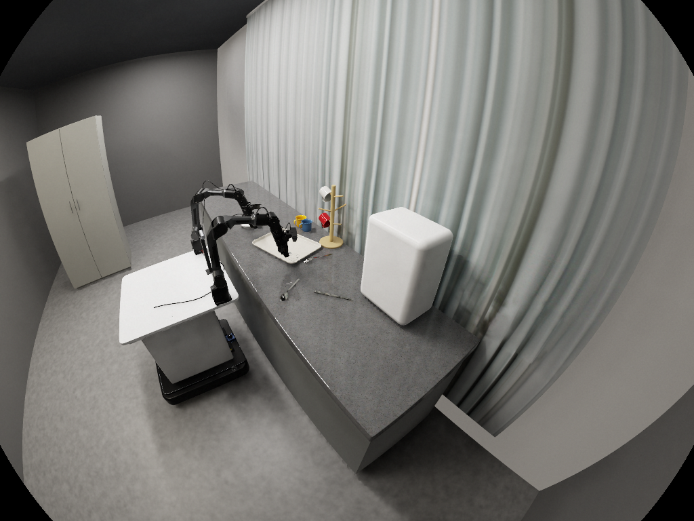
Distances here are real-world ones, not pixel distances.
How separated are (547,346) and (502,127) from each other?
2.774ft

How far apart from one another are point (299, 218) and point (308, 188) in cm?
23.6

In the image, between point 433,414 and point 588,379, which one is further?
point 433,414

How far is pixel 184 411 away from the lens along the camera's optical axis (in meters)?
1.42

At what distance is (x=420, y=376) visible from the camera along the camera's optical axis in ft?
3.00

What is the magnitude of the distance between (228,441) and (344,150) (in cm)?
191.0

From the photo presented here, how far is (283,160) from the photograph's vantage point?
6.859 feet

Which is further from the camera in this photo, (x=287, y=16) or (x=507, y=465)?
(x=287, y=16)

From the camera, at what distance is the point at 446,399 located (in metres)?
1.52

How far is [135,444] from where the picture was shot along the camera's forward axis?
43.50 inches

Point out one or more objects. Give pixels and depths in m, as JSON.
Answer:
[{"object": "wooden mug tree", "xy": [334, 243], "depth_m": 1.669}, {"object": "white box", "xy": [394, 260], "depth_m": 1.017}]

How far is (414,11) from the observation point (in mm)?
787

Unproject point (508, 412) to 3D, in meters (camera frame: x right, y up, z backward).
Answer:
(0.807, -0.760, -1.035)

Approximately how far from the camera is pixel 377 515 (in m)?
1.01

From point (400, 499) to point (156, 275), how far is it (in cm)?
202.6

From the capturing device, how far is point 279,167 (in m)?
2.19

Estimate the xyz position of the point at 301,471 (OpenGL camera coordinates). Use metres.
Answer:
(-0.262, -1.225, -1.229)

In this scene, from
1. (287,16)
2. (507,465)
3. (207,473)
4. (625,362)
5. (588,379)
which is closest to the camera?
(625,362)
